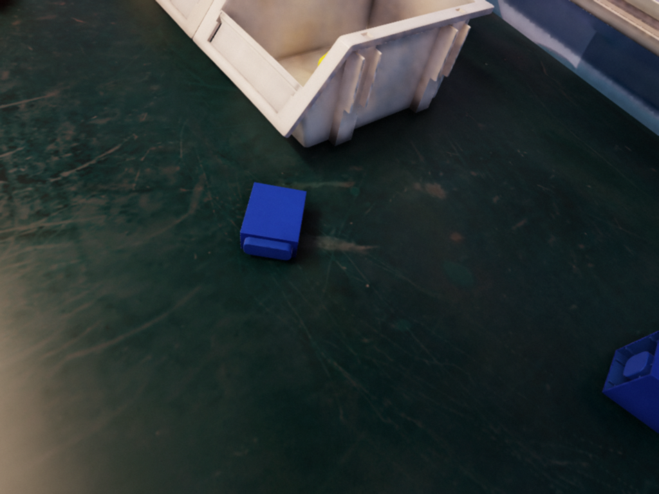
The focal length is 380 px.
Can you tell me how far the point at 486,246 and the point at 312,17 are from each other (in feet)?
0.767

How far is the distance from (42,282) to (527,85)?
42.8 cm

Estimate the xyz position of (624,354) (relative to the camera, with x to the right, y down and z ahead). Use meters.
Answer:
(0.167, 0.061, 0.218)

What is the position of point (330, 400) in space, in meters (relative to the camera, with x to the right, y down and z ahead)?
(0.000, 0.072, 0.180)

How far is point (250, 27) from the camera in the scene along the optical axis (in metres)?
0.290

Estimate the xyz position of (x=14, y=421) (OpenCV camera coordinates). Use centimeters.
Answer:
(-12.7, 7.1, 15.5)

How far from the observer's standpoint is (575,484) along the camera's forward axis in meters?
0.176

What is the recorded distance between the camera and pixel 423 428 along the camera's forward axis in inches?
7.06

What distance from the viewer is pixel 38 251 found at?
0.198 metres

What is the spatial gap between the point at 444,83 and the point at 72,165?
0.309 meters

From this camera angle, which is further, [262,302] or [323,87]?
[323,87]

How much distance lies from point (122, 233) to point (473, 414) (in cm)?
20.6

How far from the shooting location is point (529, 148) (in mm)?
321

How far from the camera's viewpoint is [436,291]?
0.736ft

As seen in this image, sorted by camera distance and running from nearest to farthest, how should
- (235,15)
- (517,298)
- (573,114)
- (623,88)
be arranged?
(517,298) → (235,15) → (573,114) → (623,88)

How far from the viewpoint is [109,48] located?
306mm

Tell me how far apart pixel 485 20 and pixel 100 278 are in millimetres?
491

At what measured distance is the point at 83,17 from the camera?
0.324 m

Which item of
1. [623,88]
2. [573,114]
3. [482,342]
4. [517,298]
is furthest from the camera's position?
[623,88]

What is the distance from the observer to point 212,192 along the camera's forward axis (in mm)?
239

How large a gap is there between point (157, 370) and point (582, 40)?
1.694ft

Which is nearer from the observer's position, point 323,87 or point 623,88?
point 323,87

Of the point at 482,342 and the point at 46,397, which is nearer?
the point at 46,397
